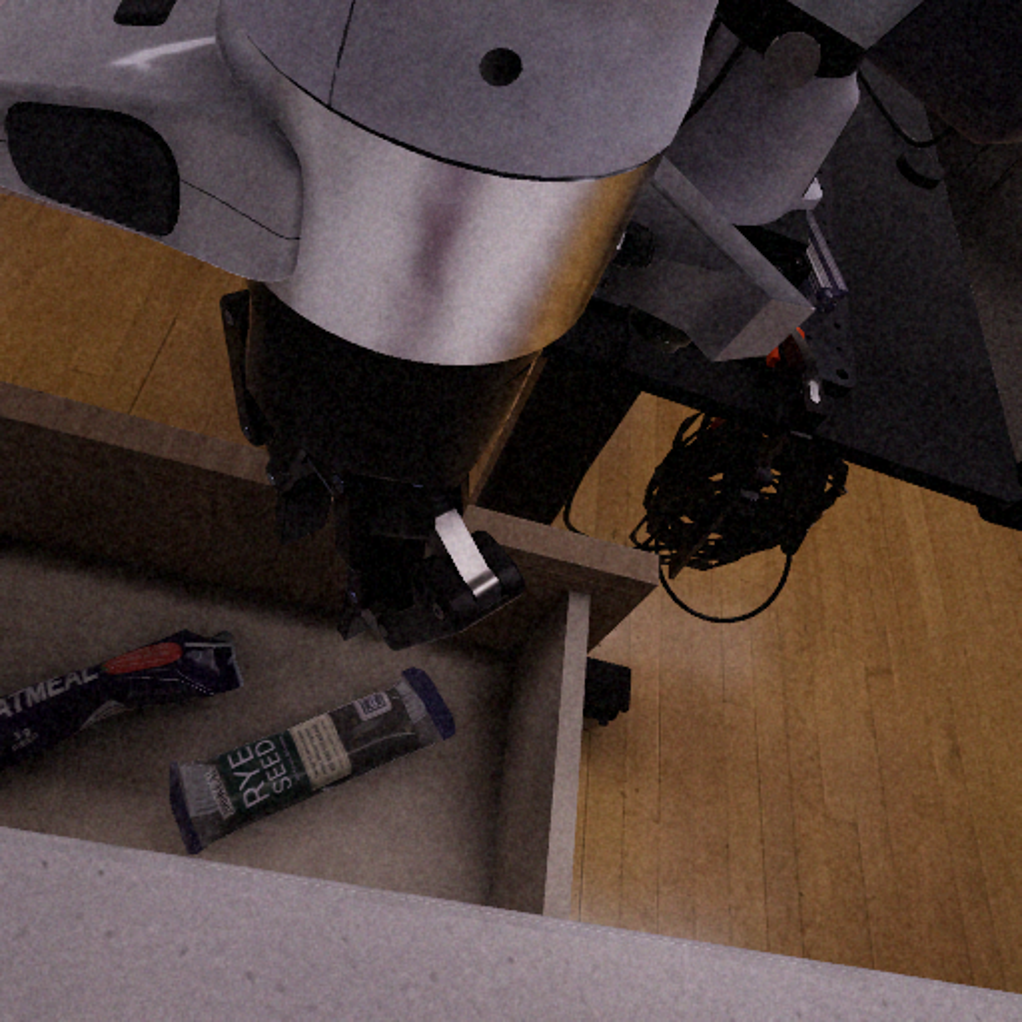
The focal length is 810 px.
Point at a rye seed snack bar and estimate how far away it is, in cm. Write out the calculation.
Location: (256, 773)
Edges: (171, 813), (436, 691)
Size in the image = sqrt((436 - 171)**2 + (813 - 691)**2) = 292 px
Physical size ~ 15.0 cm
Depth = focal length * physical size / size in the image = 810 * 15.0 / 292 = 41.6 cm
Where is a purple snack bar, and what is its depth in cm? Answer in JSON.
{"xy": [144, 667], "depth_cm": 41.1}
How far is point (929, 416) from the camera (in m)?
0.61
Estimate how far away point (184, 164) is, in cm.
14.3
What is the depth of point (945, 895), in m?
1.29
